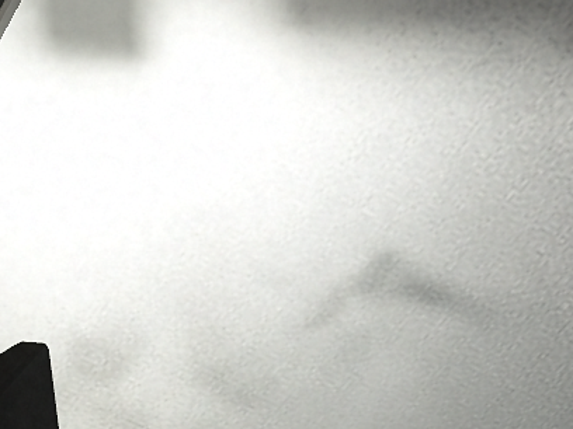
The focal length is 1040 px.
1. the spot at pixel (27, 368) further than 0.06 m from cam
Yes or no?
yes
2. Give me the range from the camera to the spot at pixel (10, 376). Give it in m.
0.096 m
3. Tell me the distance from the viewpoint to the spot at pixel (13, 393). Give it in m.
0.096 m
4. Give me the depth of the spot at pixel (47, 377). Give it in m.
0.107 m
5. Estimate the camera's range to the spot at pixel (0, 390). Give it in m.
0.093 m
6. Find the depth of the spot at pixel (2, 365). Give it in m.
0.098 m
